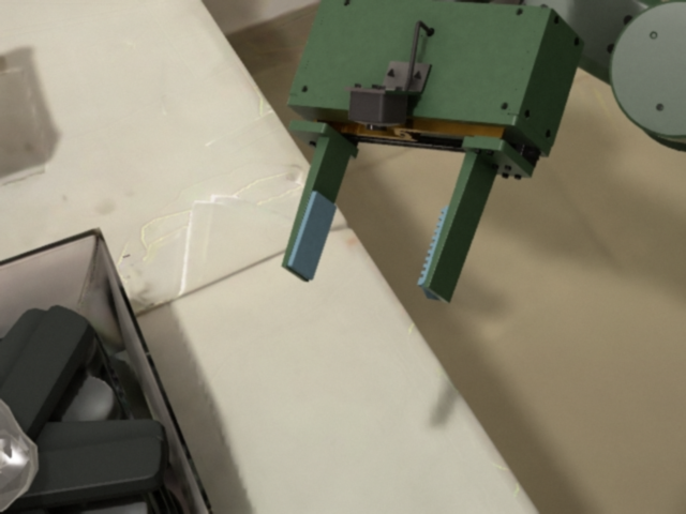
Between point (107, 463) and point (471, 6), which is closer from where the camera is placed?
point (471, 6)

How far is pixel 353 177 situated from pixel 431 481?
3.722ft

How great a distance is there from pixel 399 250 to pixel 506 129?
1.270 metres

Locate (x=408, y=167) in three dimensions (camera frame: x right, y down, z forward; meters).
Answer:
(0.077, -0.105, 2.472)

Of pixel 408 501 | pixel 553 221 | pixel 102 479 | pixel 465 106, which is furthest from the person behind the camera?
pixel 553 221

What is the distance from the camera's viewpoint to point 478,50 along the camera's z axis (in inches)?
45.21

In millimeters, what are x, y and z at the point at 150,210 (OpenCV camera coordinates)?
(-140, -34, 1541)

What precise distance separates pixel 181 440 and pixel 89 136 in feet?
1.336

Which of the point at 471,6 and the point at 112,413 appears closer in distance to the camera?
the point at 471,6

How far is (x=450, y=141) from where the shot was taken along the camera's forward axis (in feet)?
3.842

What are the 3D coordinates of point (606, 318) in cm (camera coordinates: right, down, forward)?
(28.6, 6.7, 230.0)

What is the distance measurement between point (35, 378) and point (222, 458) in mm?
155

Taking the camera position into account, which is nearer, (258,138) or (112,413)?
(112,413)

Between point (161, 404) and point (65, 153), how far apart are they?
0.344 m

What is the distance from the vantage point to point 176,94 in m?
1.614

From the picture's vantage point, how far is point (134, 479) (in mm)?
1253

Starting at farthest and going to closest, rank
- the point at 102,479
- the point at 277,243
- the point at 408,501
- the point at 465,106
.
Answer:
the point at 277,243, the point at 408,501, the point at 102,479, the point at 465,106

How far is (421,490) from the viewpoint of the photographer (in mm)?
1361

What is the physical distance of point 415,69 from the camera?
116.4 cm

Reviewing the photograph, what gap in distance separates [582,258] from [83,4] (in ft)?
2.767

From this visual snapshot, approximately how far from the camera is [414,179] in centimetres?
246.0

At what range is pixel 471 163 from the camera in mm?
1134

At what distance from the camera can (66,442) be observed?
128.6 centimetres
